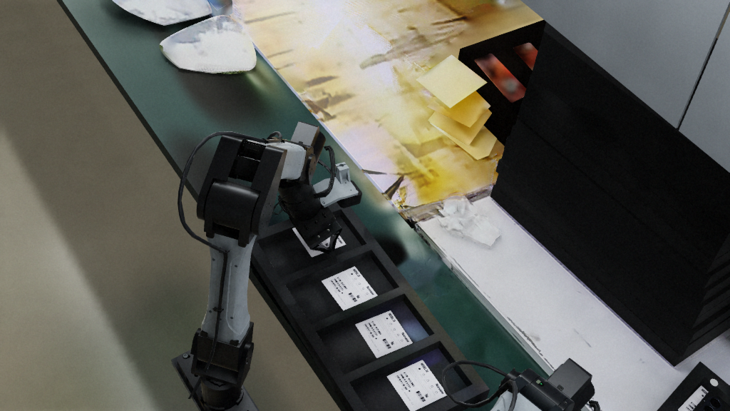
The depth of the spot at [478, 221] minus the depth of the spot at [541, 10] comes out to 0.43 m.
The photo places the white label card at [412, 377] at a depth of 1.58 m.
The camera sees the crumpled white tissue at [464, 213] at a depth of 1.81 m.
A straight line from the crumpled white tissue at [464, 213] to the spot at [541, 404] would be 0.75 m long.
From where the picture was taken, the spot at [541, 404] is about 1.09 m away.
